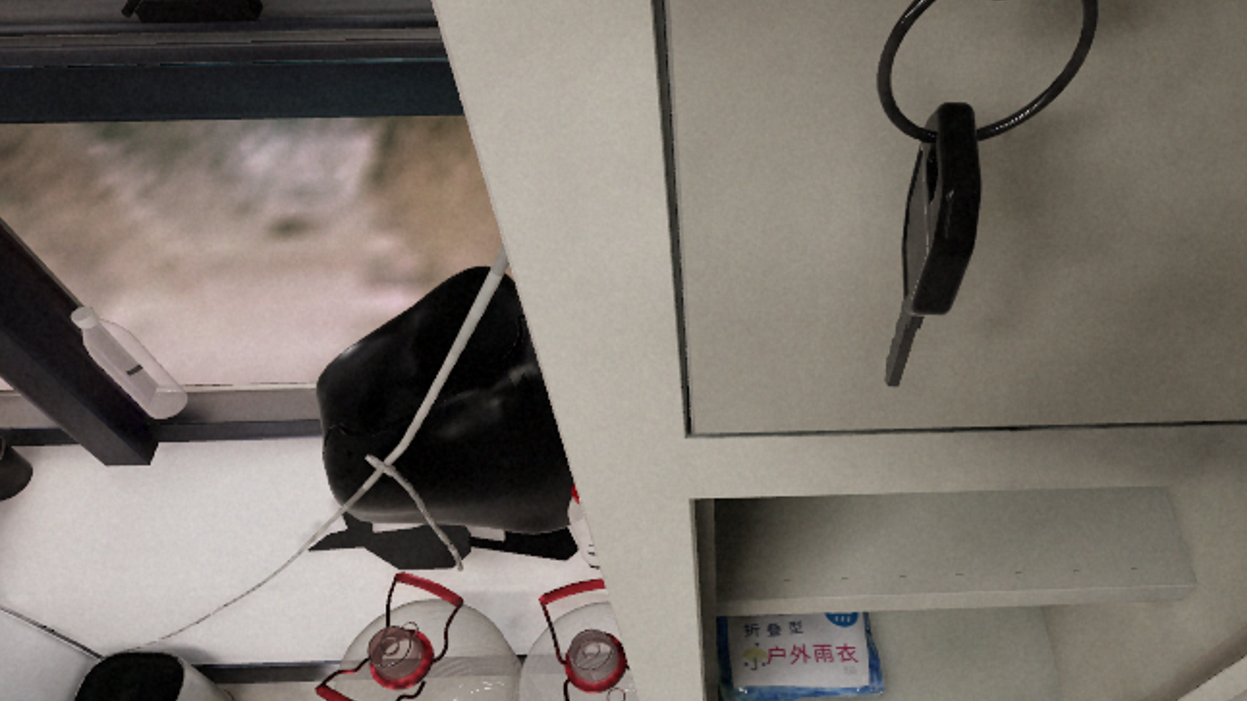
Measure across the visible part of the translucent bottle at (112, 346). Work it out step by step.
Actual span ~ 22.4 cm
Endpoints: (75, 309), (179, 413)
Apparent span = sqrt((179 - 75)**2 + (413 - 309)**2) = 147 px
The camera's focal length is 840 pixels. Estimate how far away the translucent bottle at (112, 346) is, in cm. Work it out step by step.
Distance = focal length * actual span / apparent span = 840 * 22.4 / 147 = 128.0 cm
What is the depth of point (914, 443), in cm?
21.5
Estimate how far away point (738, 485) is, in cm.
23.0
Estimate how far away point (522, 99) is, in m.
0.13
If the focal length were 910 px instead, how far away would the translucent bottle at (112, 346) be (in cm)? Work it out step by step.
Distance = focal length * actual span / apparent span = 910 * 22.4 / 147 = 138.7 cm
